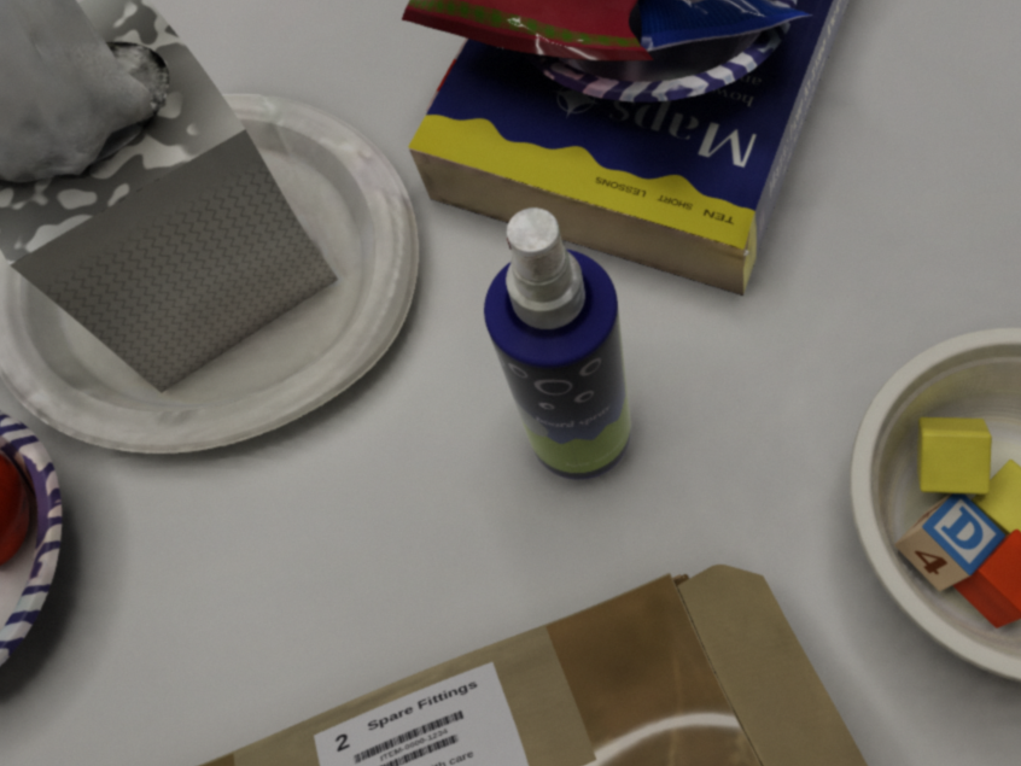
the letter block @ 961,542, width 3.9 cm
Estimate the distance from the camera to the letter block @ 961,542. 43.2 cm
